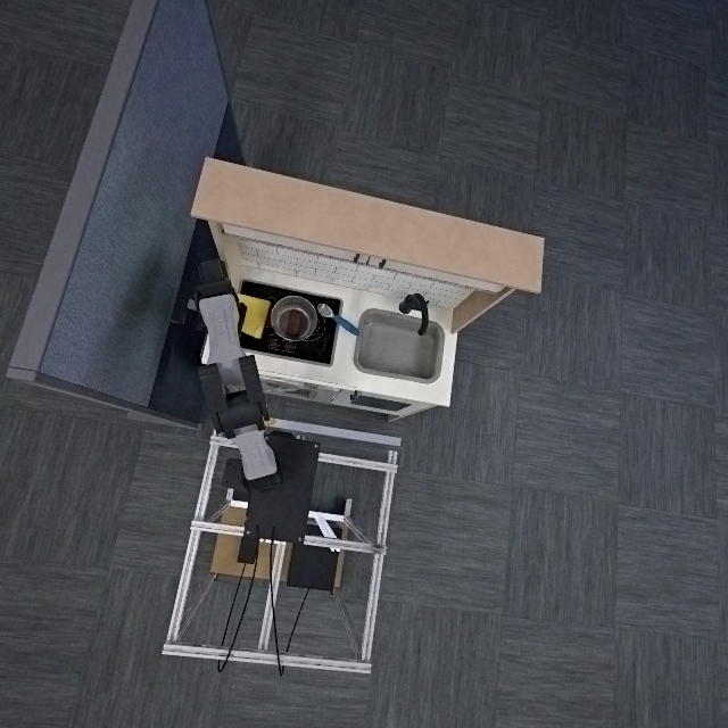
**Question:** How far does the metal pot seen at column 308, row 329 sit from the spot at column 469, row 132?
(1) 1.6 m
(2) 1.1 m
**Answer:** (1)

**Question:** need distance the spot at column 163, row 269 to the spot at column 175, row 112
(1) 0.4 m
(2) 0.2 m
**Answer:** (1)

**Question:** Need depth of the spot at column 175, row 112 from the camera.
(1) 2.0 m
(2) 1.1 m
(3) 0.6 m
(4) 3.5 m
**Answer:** (2)

